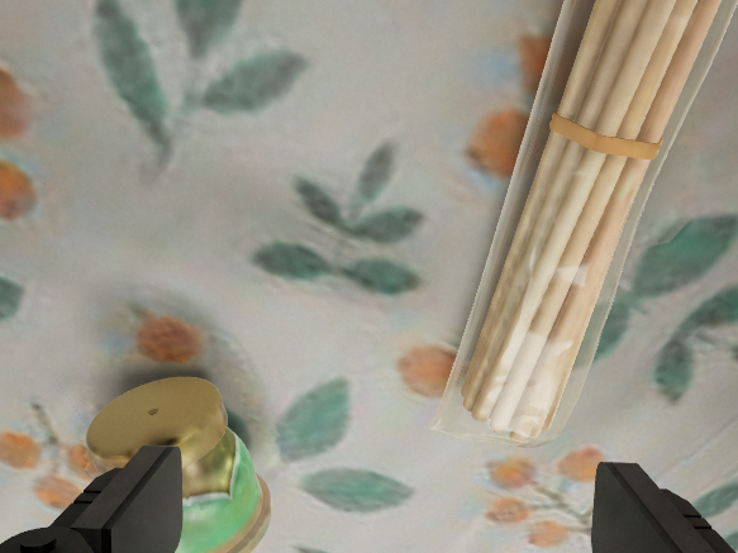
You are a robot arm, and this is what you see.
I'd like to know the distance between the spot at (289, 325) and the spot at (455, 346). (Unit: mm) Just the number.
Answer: 60
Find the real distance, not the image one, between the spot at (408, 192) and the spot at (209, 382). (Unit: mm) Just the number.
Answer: 102
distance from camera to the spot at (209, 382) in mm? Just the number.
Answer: 252
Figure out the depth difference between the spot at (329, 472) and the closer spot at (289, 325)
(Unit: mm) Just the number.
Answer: 40
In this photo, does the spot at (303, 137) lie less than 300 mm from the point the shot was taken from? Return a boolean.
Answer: True
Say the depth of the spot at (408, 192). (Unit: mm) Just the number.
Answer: 219
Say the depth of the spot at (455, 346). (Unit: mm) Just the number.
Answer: 250
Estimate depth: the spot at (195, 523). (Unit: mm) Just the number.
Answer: 228
